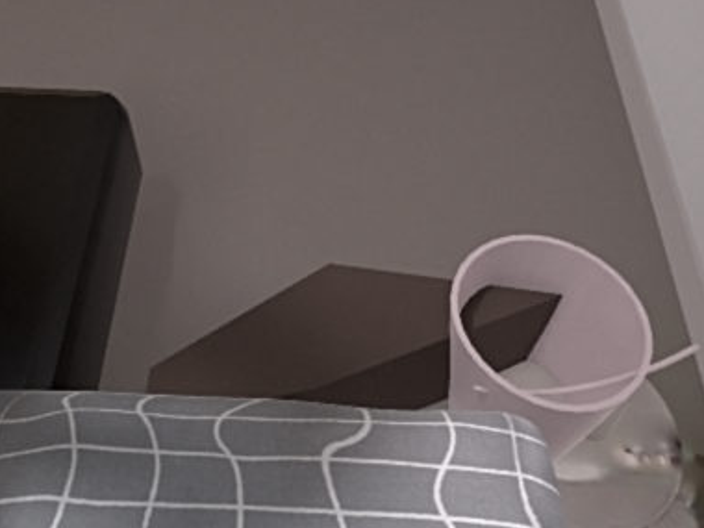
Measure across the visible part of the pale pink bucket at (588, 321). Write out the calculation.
Physical size ~ 23.4 cm
Opposite edges: (457, 273), (611, 411)
Apparent size = sqrt((611 - 457)**2 + (411 - 273)**2) = 207 px
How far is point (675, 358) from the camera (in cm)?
84.1
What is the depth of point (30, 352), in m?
0.85
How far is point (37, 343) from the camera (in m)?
0.86
